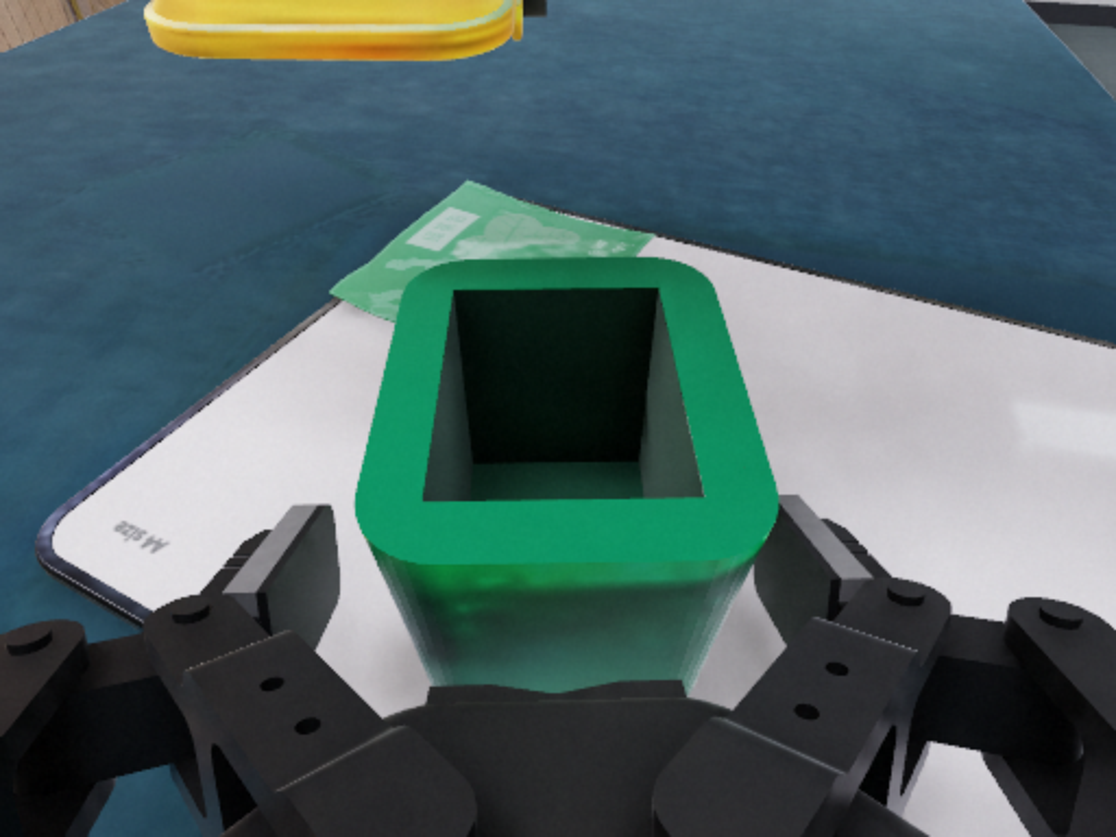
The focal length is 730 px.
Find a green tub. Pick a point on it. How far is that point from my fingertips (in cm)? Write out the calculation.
Where the fingertips would meet: at (547, 530), depth ≈ 15.5 cm
Green tub: at (543, 456), depth ≈ 19.5 cm
Ahead = object depth − fingertip depth = 19.5 − 15.5 = 4.0 cm
Right of the fingertips ≈ -0.2 cm
Down from the fingertips ≈ -1.4 cm
Distance = √(ahead² + right² + down²) = √(4.0² + (-0.2)² + (-1.4)²) = 4.2 cm
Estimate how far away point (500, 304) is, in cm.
16.1
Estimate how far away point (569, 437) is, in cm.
19.0
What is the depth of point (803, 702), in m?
0.075
